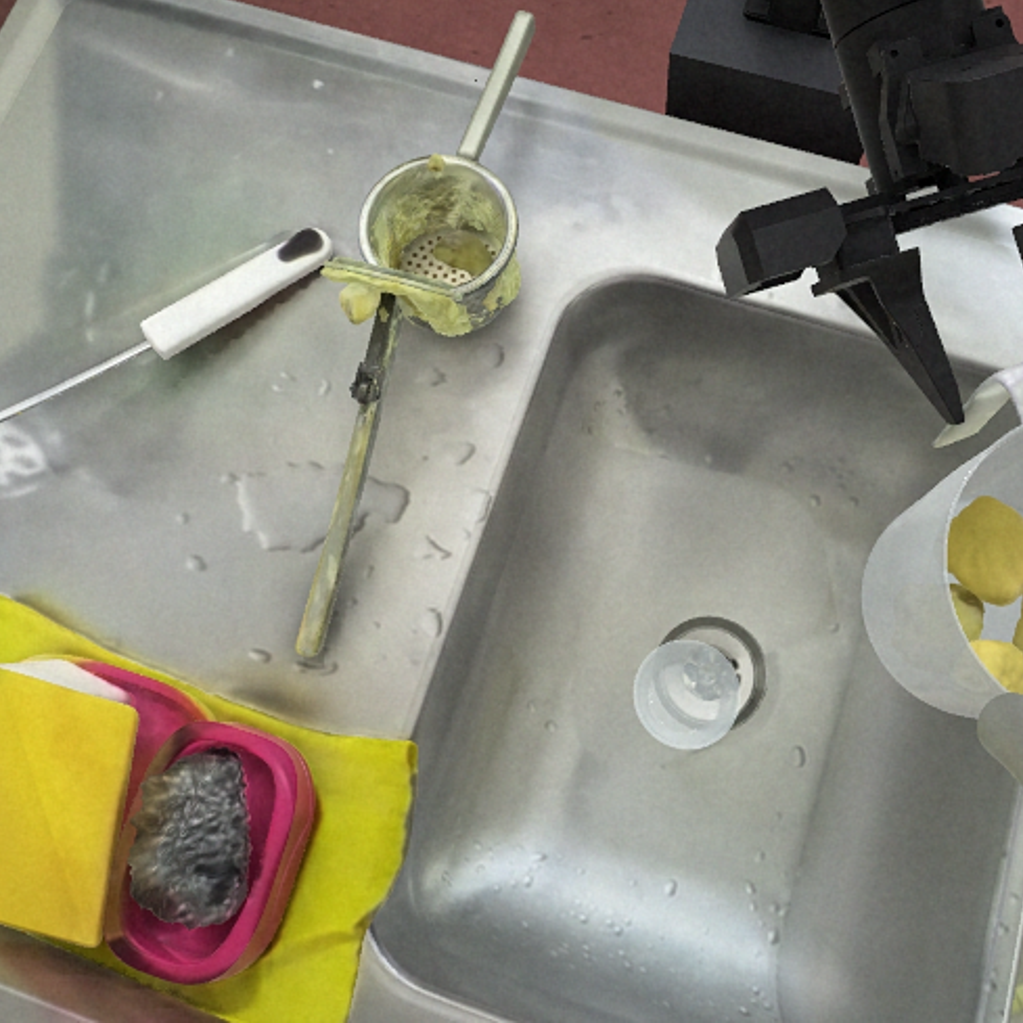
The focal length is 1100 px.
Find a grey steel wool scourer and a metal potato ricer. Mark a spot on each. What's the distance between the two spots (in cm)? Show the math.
Grey steel wool scourer: at (206, 808), depth ≈ 53.6 cm
Metal potato ricer: at (432, 220), depth ≈ 66.4 cm
Offset across the image ≈ 32.4 cm
Depth offset = 66.4 - 53.6 = 12.8 cm
Distance = sqrt(offset across the image^2 + depth offset^2) = sqrt(32.4^2 + 12.8^2) = 34.8 cm
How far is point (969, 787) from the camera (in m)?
0.640
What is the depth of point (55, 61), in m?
0.720
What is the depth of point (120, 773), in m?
0.547
